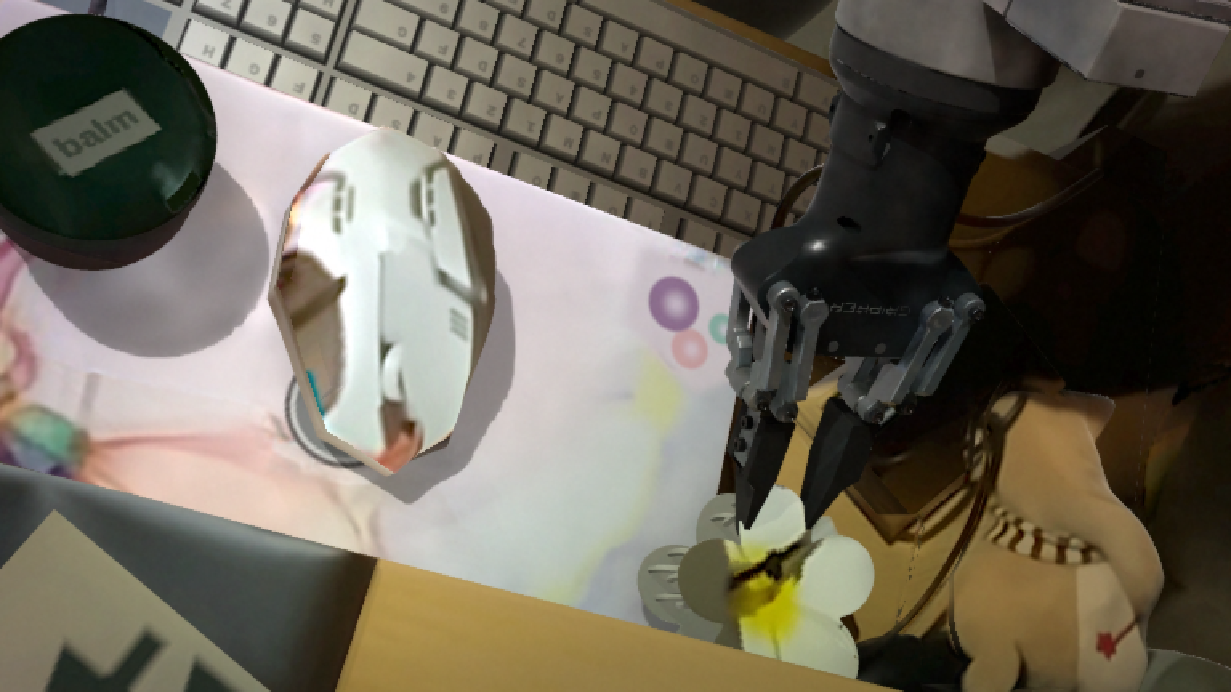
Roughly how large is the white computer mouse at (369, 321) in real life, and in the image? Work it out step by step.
Physical size ≈ 12.1 cm
Edges: (329, 443), (428, 145)
Apparent size = √((428 - 329)² + (443 - 145)²) = 314 px
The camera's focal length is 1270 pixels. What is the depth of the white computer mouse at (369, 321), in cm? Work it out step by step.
Distance from the camera = focal length × physical size / apparent size = 1270 × 12.1 / 314 = 48.9 cm
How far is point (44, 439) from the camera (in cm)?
45.6
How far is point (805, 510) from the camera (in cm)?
50.8
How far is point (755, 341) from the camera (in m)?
0.476
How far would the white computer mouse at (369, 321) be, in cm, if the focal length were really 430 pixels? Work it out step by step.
Distance from the camera = focal length × physical size / apparent size = 430 × 12.1 / 314 = 16.6 cm
